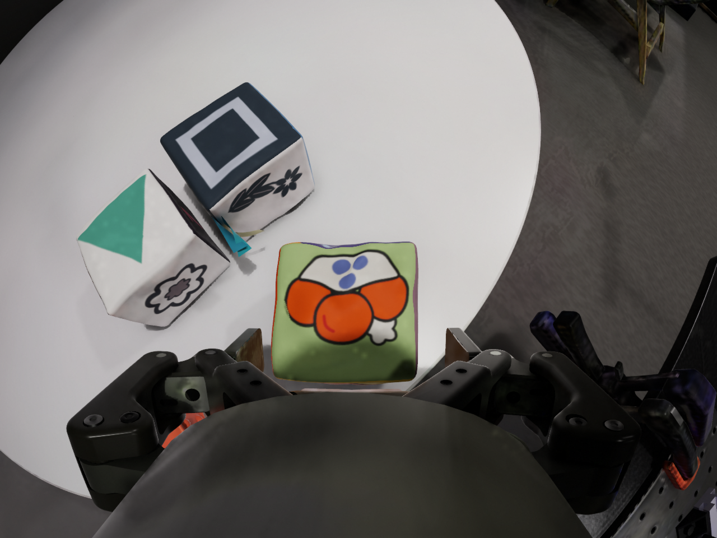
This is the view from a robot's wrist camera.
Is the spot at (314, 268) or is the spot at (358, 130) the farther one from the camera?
The spot at (358, 130)
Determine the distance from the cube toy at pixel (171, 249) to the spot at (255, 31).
Approximately 31.2 cm
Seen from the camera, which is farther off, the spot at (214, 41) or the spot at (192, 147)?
The spot at (214, 41)
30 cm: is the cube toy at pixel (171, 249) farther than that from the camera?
No
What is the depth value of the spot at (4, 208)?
Approximately 29.2 cm
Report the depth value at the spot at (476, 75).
Approximately 32.8 cm
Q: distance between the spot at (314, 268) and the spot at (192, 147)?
Approximately 11.8 cm
